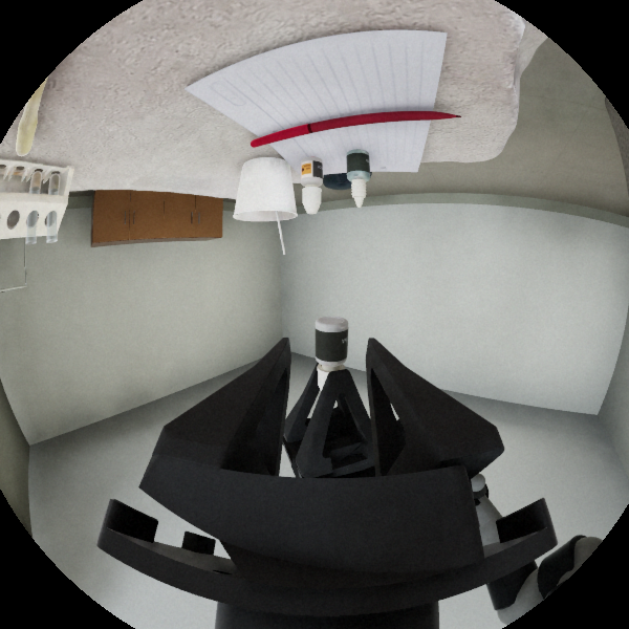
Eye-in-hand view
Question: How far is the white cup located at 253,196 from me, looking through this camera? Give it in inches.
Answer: 9 inches

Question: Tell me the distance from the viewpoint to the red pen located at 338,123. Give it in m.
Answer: 0.14 metres

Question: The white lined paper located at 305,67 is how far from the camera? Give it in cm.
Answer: 8 centimetres

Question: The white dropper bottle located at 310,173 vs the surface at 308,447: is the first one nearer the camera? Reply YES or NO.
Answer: NO

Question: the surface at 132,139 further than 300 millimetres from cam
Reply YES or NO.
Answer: NO

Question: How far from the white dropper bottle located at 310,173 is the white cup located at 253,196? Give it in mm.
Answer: 60 millimetres

